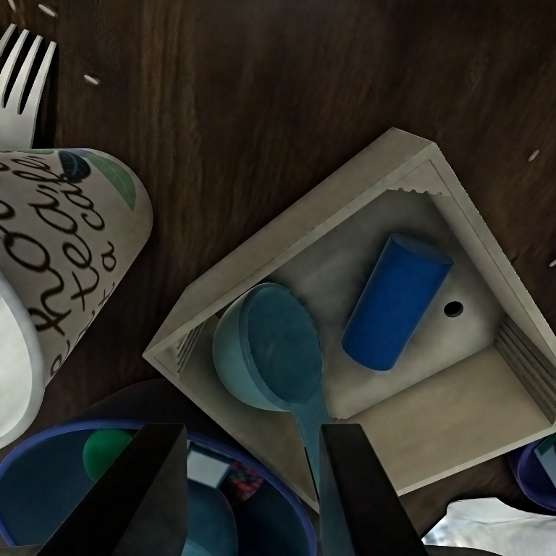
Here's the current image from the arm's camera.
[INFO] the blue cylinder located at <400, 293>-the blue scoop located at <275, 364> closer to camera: The blue cylinder.
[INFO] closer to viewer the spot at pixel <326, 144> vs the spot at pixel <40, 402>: The spot at pixel <40, 402>.
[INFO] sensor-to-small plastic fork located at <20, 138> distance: 16.7 cm.
